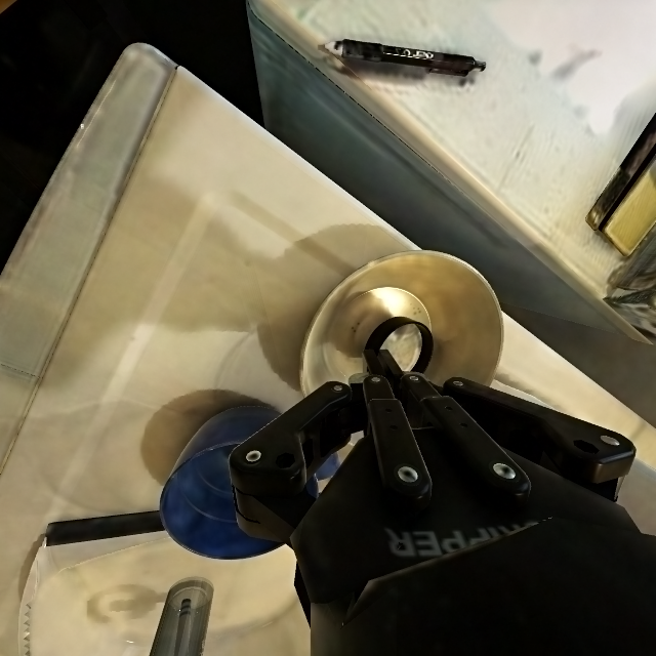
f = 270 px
Comparing the spot at pixel <443, 513> with the black pen near <440, 63>, the object at greater depth is the black pen near <440, 63>.
The clear container near <173, 632> is at a depth of 8.9 inches.
Looking at the spot at pixel <460, 15> and the spot at pixel <254, 310>, the camera sits closer to the spot at pixel <254, 310>.
As for the spot at pixel <442, 103> and the spot at pixel <398, 477>, the farther away is the spot at pixel <442, 103>.
The image puts the spot at pixel <39, 624> at a depth of 8.5 inches.
